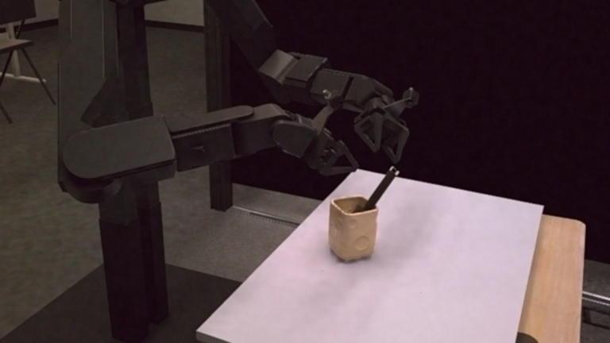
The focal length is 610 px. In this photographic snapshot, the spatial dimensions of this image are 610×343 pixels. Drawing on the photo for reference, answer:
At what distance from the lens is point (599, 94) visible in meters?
2.096

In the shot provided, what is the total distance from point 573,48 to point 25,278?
214.7cm

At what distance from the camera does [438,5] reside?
224.9 centimetres

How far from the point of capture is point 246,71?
260.3cm

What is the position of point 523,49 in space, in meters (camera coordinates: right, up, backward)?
(0.773, 0.431, -2.155)

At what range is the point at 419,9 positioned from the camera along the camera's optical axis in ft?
7.414

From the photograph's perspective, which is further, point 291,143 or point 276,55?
point 276,55

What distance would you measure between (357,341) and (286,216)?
1.815 m

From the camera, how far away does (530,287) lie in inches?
48.22

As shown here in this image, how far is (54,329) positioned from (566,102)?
1.803m

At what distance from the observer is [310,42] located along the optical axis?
96.86 inches

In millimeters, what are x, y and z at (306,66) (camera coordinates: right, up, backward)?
(3, 264, -1532)

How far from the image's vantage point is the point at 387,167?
8.224 feet

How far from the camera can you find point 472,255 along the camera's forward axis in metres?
1.293

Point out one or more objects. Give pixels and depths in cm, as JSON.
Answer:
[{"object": "beige square cup", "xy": [353, 242], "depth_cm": 123.2}]

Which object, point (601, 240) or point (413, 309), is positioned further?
point (601, 240)

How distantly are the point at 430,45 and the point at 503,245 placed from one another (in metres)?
1.156

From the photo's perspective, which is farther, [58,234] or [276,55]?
[58,234]
